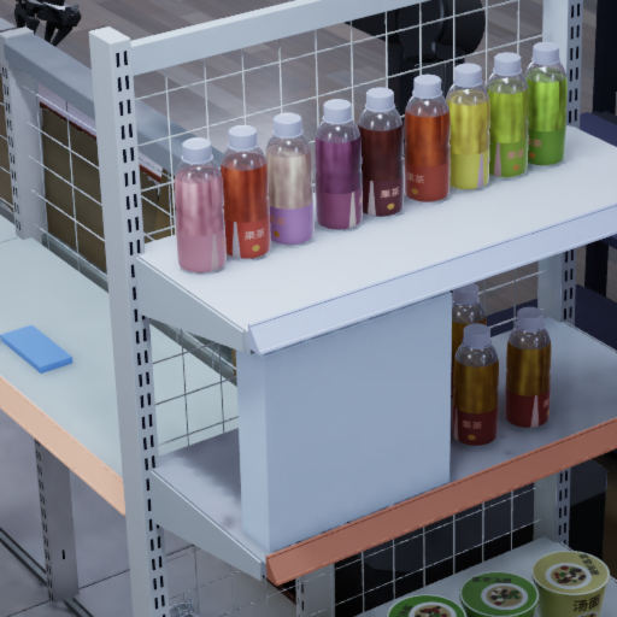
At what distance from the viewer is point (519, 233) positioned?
2.92 meters

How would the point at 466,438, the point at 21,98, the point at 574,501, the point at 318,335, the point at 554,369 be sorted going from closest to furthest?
the point at 318,335 → the point at 466,438 → the point at 554,369 → the point at 21,98 → the point at 574,501

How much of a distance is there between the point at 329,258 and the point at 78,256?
106.8cm

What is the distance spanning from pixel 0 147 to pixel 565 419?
137.8 cm

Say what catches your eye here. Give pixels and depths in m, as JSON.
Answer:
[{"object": "tea bottle", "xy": [471, 389], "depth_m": 3.019}, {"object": "juice bottle", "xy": [193, 182], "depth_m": 2.770}]

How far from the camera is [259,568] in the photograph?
282.5 cm

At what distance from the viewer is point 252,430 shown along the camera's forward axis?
2780 millimetres

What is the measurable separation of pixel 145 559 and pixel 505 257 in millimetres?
683

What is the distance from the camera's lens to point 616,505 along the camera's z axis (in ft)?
15.86

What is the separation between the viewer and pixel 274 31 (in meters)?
2.91

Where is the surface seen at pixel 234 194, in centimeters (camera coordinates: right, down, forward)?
(-9.6, -14.8, 282.1)

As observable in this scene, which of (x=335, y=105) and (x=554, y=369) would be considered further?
(x=554, y=369)

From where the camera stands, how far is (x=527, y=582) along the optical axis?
328.4 cm

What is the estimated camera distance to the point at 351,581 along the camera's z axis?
4272 millimetres

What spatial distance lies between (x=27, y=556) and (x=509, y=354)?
1732 mm

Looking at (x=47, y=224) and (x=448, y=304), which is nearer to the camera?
(x=448, y=304)

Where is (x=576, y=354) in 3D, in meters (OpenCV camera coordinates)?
(0.407, 0.070, 3.299)

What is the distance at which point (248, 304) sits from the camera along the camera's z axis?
2.75m
